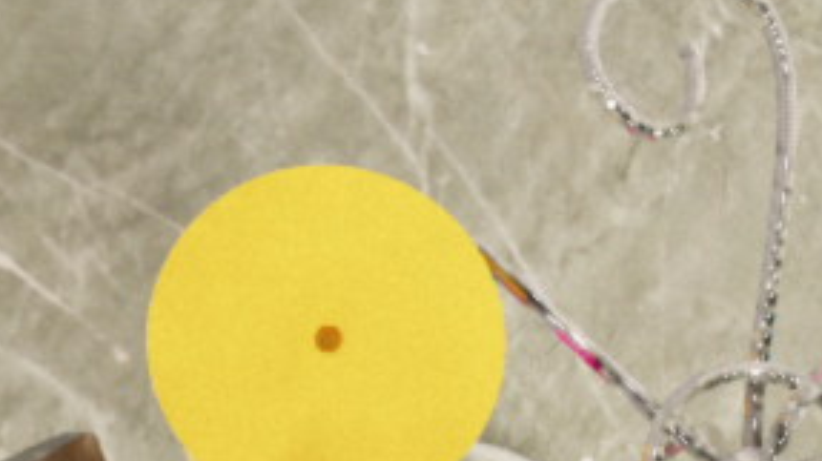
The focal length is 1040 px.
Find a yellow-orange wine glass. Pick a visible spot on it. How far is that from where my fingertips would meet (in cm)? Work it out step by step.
Where the fingertips would meet: at (409, 446), depth ≈ 14.3 cm
Yellow-orange wine glass: at (345, 336), depth ≈ 22.2 cm
Forward = object depth - fingertip depth = 22.2 - 14.3 = 7.9 cm
Right of the fingertips ≈ -1.2 cm
Down from the fingertips ≈ -1.7 cm
Total distance = sqrt(forward^2 + right^2 + down^2) = sqrt(7.9^2 + (-1.2)^2 + (-1.7)^2) = 8.2 cm
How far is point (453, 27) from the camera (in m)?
0.641
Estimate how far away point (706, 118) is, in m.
0.649
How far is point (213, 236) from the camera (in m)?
0.220
